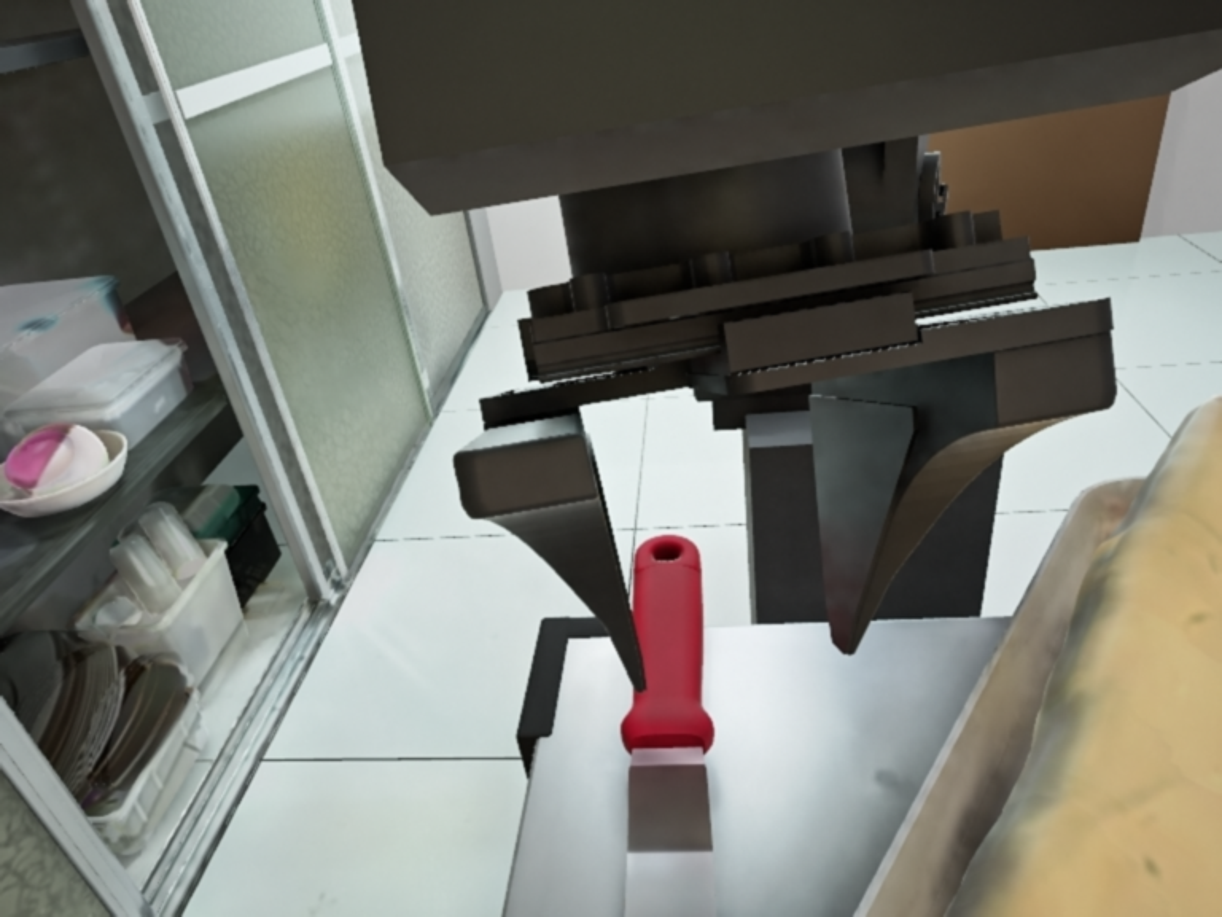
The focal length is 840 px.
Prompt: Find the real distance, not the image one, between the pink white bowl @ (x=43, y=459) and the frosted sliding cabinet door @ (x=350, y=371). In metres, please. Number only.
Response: 0.75

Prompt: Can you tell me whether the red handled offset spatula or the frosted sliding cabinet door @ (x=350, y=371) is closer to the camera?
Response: red handled offset spatula

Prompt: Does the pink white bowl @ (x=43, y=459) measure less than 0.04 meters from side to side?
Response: No

